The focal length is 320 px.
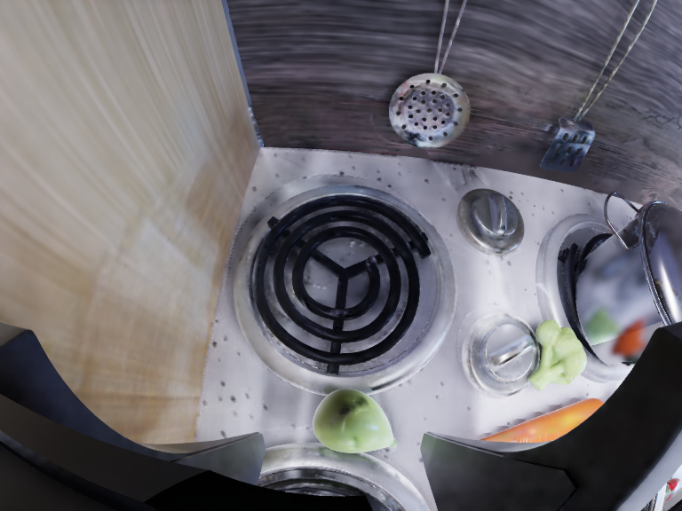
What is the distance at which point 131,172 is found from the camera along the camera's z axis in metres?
0.095

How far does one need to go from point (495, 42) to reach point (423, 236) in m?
0.125

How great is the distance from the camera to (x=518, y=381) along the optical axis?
0.519 ft

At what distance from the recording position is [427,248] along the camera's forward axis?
0.180m

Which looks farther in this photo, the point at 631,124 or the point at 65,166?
the point at 631,124

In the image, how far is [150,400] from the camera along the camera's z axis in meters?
0.112

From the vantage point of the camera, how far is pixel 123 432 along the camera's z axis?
90 millimetres

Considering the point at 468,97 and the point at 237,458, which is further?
the point at 468,97

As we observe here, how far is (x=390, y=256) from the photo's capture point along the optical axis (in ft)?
0.584

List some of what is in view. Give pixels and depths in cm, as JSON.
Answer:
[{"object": "hanging utensil", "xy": [566, 128], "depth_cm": 16.1}, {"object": "silver pot", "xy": [603, 302], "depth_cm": 13.3}, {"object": "green broccoli", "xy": [558, 350], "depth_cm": 14.6}, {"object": "green vegetable", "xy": [355, 411], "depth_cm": 13.2}, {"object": "hanging slotted spoon", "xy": [437, 78], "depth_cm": 16.2}]

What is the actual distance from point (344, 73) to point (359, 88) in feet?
0.048

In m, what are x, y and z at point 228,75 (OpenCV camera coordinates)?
(-0.067, -0.107, 0.159)

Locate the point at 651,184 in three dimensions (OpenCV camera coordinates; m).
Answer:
(0.299, -0.069, 0.193)

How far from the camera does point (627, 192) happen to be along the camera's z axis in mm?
215

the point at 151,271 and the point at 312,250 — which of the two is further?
the point at 312,250

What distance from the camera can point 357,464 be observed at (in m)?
0.138

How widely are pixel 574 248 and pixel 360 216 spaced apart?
6.08 inches

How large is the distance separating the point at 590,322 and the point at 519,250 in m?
0.074
